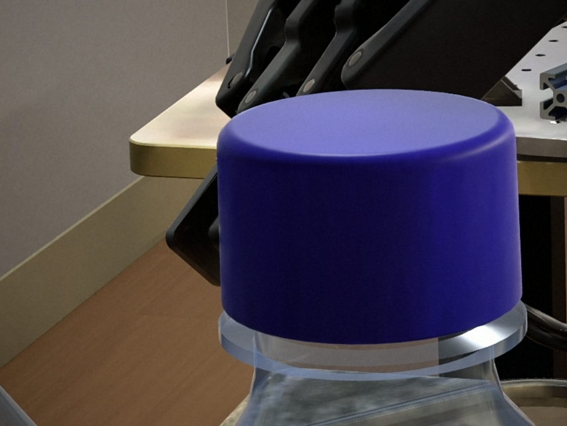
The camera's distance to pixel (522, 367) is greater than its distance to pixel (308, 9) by 32.3 inches.
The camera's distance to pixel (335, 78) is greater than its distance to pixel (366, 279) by 15.8 inches.
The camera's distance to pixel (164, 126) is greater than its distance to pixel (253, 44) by 31.0 inches.
